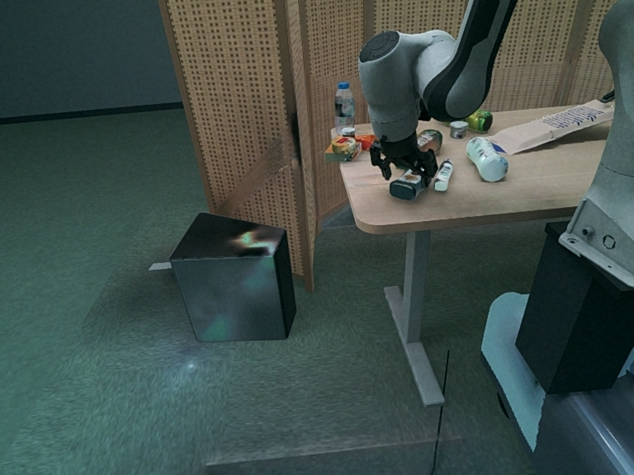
**What's farther from the viewpoint: the food box at pixel x=329, y=152 or the white bottle at pixel x=482, y=157?**
The food box.

**quick q: point x=271, y=214 farther from cam than the water bottle at pixel x=343, y=111? Yes or no?**
Yes.

**Distance of the food box at pixel x=329, y=152 relative to the water bottle at pixel x=343, y=111? [centimetres]**
22.1cm.

**Is point x=205, y=101 at a shallower depth than the long flat packet at pixel x=516, y=136? Yes or no?**
No.

**How far from the camera would you say point x=343, y=157 is? [centimetres]**
112.1cm.

